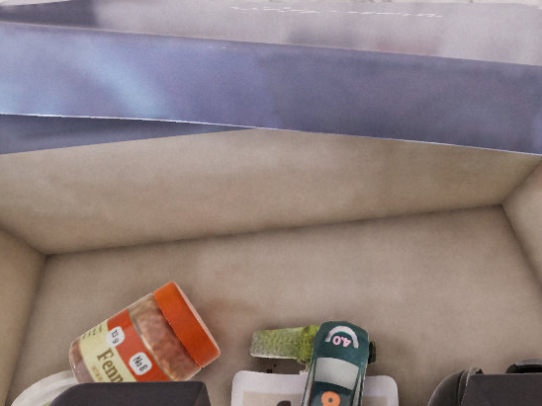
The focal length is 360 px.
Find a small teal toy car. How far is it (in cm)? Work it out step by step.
Position in the image: (337, 395)
Opposite edges: (305, 384), (362, 392)
Size in pixels = √((362 − 305)² + (392 − 384)²) = 58 px
Actual size ≈ 2.4 cm
Distance = focal length × actual size / size in pixels = 360 × 2.4 / 58 = 14.9 cm
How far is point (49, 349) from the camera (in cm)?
19.7
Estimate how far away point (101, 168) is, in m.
0.166
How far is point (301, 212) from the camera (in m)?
0.222
